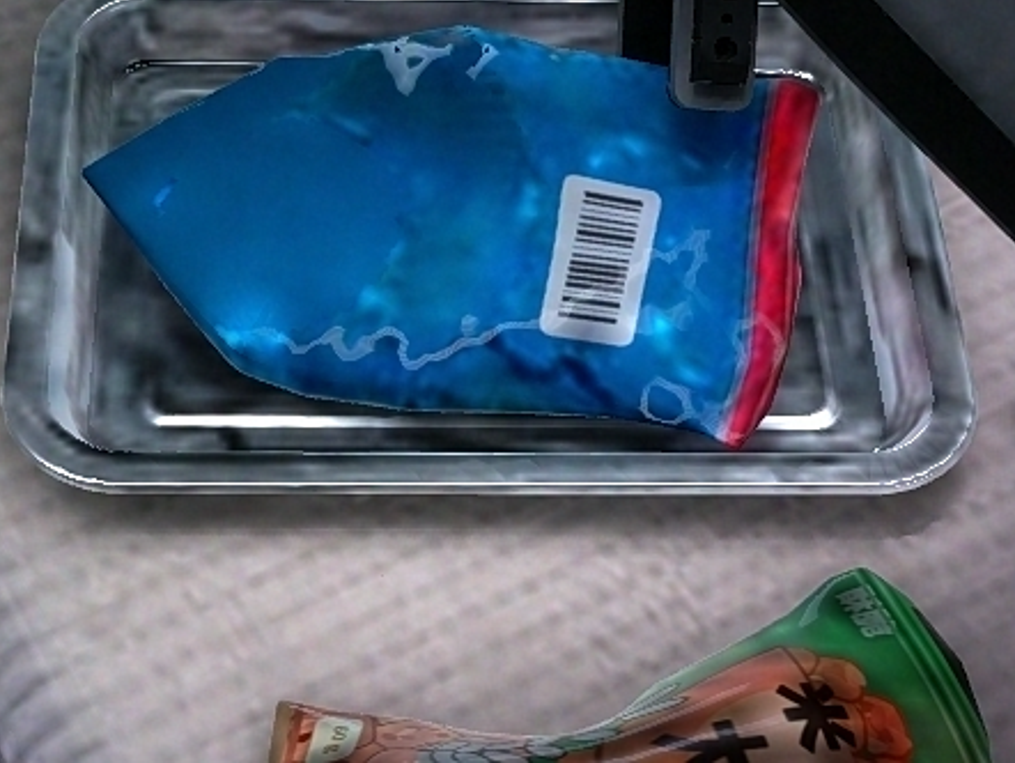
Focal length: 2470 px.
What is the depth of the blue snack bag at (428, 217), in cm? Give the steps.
Real span ≈ 19.7 cm
Opposite edges: (83, 177), (798, 260)
Apparent span = √((798 - 83)² + (260 - 177)²) = 720 px
Depth = focal length · real span / apparent span = 2470 · 19.7 / 720 = 67.6 cm
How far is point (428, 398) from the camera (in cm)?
63.7
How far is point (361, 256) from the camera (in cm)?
65.2
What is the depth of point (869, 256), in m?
0.69
